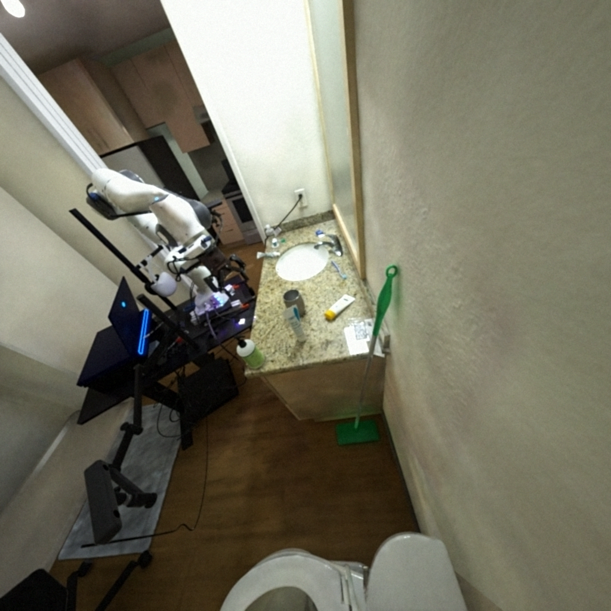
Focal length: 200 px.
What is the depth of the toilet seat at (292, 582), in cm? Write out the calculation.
True span ≈ 36.3 cm
Endpoints: (237, 582), (340, 582)
Span in the image = 340 − 237 = 103 px
Distance from the camera = focal length × true span ÷ span in the image = 200 × 36.3 ÷ 103 = 70.5 cm
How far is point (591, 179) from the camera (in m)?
0.122
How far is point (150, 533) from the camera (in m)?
1.186
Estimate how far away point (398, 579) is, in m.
0.424
